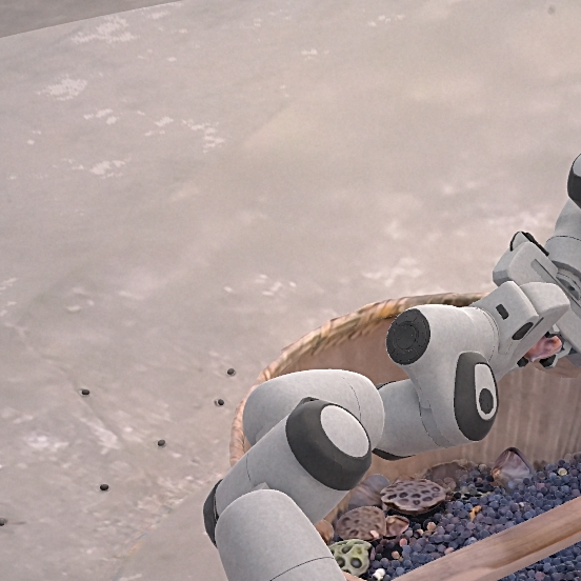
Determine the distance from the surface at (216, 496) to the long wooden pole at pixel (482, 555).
About 0.4 m.
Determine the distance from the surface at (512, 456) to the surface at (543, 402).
About 0.1 m.
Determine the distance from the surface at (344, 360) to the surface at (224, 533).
About 0.9 m.
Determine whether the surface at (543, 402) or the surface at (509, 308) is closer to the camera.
the surface at (509, 308)
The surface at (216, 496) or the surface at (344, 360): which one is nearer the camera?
That would be the surface at (216, 496).
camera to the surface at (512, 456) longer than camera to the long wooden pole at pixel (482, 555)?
Yes.
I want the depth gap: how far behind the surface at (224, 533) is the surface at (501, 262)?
The surface at (501, 262) is 0.6 m farther back.
